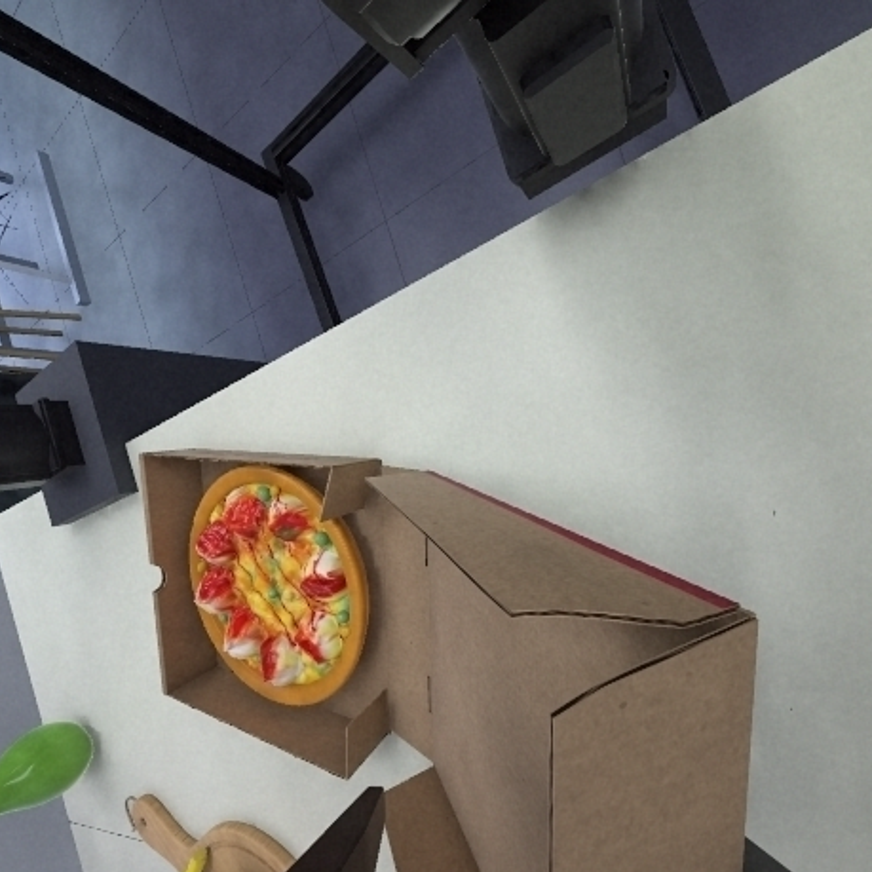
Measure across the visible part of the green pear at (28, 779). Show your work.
Actual span ≈ 6.7 cm
Endpoints: (8, 748), (44, 803)
Apparent span = √((44 - 8)² + (803 - 748)²) = 66 px
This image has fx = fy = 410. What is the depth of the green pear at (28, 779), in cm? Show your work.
Distance = focal length · actual span / apparent span = 410 · 6.7 / 66 = 41.6 cm
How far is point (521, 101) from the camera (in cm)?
12.9
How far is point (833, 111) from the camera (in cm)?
14.7
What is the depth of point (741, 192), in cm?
16.1
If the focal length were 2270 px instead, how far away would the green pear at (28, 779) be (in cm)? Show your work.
Distance = focal length · actual span / apparent span = 2270 · 6.7 / 66 = 230.4 cm
